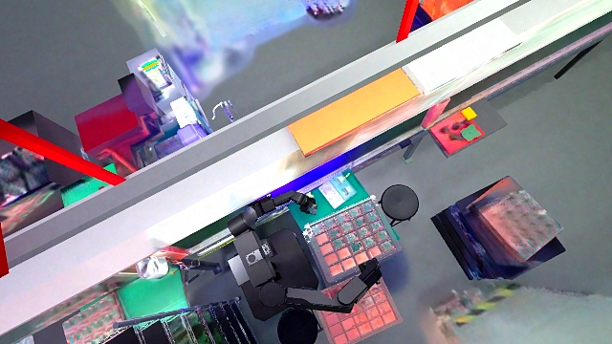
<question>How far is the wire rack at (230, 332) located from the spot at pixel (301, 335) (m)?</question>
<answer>0.5 metres.</answer>
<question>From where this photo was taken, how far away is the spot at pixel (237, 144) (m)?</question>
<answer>1.0 metres.</answer>
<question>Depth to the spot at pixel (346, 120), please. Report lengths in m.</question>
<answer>1.9 metres.</answer>
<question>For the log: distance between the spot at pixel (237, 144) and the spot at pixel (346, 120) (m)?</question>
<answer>1.0 metres.</answer>
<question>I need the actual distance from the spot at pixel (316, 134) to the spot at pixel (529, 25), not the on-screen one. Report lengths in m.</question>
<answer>1.6 metres.</answer>
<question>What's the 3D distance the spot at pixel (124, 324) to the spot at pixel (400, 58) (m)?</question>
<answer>1.5 metres.</answer>
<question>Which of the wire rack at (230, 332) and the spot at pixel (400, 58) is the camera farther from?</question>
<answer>The wire rack at (230, 332).</answer>
